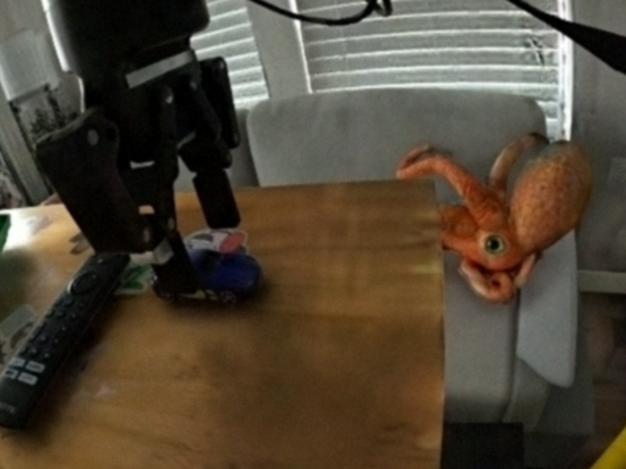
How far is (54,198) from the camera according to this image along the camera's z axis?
51.52 inches

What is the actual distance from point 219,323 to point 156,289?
0.161 ft

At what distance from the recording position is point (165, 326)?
0.702 feet

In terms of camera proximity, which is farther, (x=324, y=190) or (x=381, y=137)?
(x=381, y=137)

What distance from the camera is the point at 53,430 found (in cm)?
15.5

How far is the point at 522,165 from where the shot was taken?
958mm

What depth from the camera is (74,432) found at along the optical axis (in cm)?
15.4

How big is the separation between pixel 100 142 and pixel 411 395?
15.8 cm

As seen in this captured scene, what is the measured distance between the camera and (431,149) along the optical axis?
3.247 feet

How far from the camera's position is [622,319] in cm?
114.4

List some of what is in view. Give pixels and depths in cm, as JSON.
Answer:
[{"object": "black remote control", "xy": [33, 373], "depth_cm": 17.1}]

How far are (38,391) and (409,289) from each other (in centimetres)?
20.9

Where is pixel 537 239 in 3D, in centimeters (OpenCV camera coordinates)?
(47.3, 1.1, 74.5)

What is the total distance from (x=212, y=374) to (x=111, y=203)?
97 millimetres

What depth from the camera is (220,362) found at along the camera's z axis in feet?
0.61

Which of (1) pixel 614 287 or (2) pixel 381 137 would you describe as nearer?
(2) pixel 381 137

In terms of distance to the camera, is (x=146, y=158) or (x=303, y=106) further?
(x=303, y=106)

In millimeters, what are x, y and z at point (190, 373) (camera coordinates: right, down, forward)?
(-60, 70, 182)
